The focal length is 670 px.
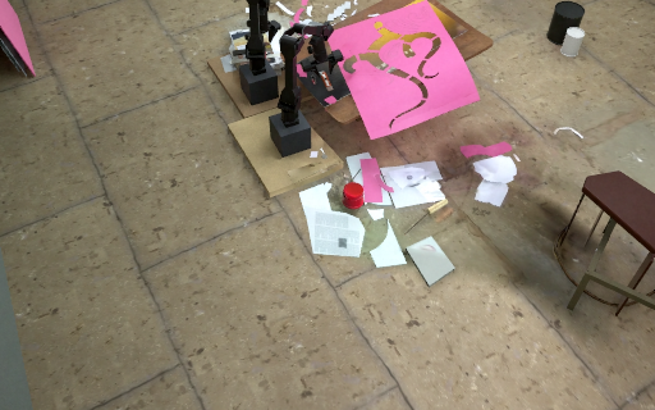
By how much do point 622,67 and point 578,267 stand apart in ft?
4.345

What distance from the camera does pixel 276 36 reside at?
11.400 ft

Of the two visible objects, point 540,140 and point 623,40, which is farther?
point 623,40

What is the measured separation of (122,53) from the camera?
347.7 centimetres

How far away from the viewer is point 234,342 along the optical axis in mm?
2426

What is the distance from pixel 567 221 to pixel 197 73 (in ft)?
6.215

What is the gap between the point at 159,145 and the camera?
3.055 m

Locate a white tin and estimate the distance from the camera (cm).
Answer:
(575, 36), 338.5 cm

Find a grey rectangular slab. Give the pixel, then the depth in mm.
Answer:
[429, 262], 2631 mm

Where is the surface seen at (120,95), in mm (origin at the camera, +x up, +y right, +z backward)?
(533, -1006, -3270)

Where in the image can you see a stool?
[605,191]

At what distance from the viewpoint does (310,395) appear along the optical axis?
7.546ft

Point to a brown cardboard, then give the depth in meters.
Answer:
(297, 173), 2.895 meters

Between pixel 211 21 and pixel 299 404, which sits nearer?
pixel 299 404

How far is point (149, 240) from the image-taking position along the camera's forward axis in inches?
106.92

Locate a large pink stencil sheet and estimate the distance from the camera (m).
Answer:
[378, 113], 2.865 m

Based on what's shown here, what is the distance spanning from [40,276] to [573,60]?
8.920 feet

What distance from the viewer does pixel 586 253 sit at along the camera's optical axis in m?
2.681

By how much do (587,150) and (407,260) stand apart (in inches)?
41.50

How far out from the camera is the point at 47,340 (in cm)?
243.1

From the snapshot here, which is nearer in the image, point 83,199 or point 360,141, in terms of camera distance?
point 83,199

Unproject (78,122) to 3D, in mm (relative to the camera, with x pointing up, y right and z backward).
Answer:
(387, -1167, -3149)
